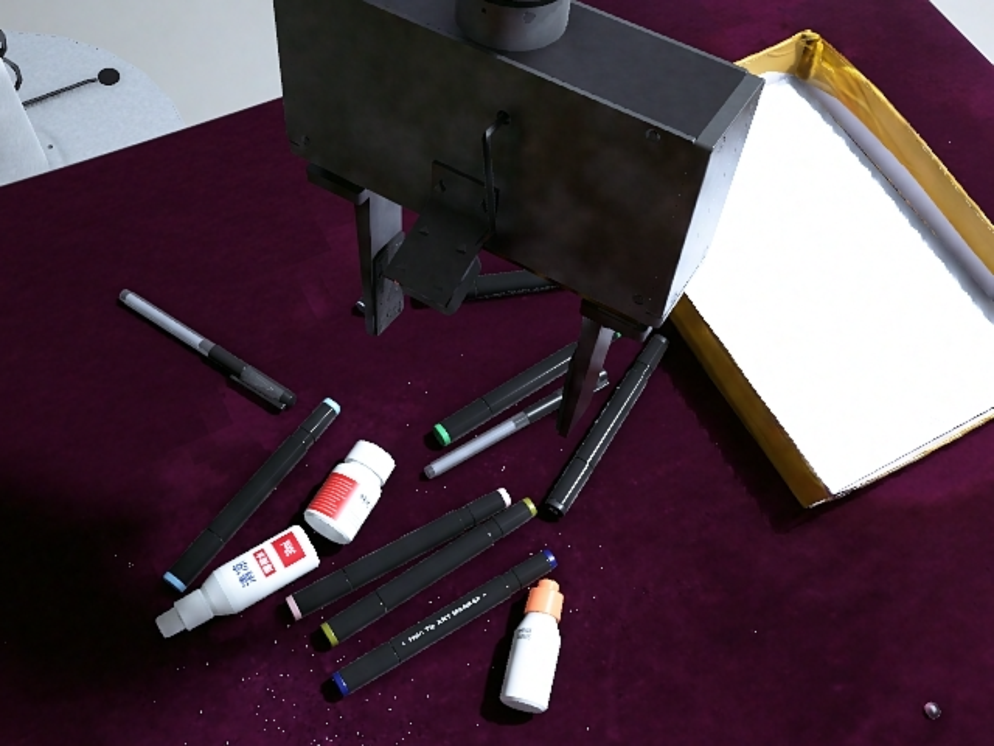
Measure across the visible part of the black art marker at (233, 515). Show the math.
Real size ≈ 12.3 cm
Edges: (171, 585), (308, 432)
Apparent size = √((308 - 171)² + (585 - 432)²) = 205 px
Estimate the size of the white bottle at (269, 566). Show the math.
Real size ≈ 6.7 cm
Edges: (206, 602), (310, 543)
Apparent size = √((310 - 206)² + (602 - 543)²) = 120 px
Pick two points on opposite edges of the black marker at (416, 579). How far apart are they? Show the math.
Real size ≈ 12.3 cm
Edges: (325, 637), (499, 527)
Apparent size = √((499 - 325)² + (637 - 527)²) = 206 px
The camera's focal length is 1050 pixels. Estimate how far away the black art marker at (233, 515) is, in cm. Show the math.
Depth = focal length · real size / apparent size = 1050 · 12.3 / 205 = 63.0 cm
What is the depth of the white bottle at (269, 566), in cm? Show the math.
Depth = focal length · real size / apparent size = 1050 · 6.7 / 120 = 58.6 cm
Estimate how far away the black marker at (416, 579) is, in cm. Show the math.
Depth = focal length · real size / apparent size = 1050 · 12.3 / 206 = 62.7 cm
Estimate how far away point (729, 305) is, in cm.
75.3
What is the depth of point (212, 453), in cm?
66.7
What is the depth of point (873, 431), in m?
0.718
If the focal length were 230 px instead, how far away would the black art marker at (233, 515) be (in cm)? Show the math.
Depth = focal length · real size / apparent size = 230 · 12.3 / 205 = 13.8 cm
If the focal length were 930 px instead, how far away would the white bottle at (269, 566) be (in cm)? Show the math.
Depth = focal length · real size / apparent size = 930 · 6.7 / 120 = 51.9 cm
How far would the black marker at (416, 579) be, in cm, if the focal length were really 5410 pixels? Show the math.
Depth = focal length · real size / apparent size = 5410 · 12.3 / 206 = 323.0 cm
